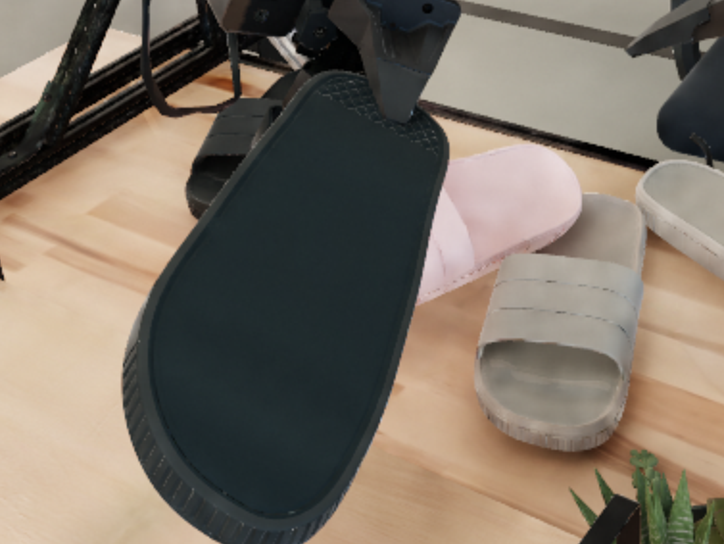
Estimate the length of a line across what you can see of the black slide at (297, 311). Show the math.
Real size ~ 9.0 cm
Opposite edges: (176, 251), (399, 363)
Size in the image = sqrt((399 - 176)**2 + (363 - 251)**2) = 250 px
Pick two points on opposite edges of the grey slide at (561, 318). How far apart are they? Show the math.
Real size ~ 9.7 cm
Opposite edges: (488, 306), (637, 331)
Size in the image = sqrt((637 - 488)**2 + (331 - 306)**2) = 151 px
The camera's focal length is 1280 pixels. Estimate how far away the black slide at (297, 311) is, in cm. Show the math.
Depth = focal length * real size / size in the image = 1280 * 9.0 / 250 = 46.1 cm
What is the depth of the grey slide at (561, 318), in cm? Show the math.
Depth = focal length * real size / size in the image = 1280 * 9.7 / 151 = 82.2 cm
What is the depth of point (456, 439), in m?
0.797
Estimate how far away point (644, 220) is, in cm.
94.1
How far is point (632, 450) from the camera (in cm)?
77.1
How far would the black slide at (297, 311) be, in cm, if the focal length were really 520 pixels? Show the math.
Depth = focal length * real size / size in the image = 520 * 9.0 / 250 = 18.7 cm
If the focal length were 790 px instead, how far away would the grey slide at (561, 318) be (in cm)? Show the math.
Depth = focal length * real size / size in the image = 790 * 9.7 / 151 = 50.7 cm
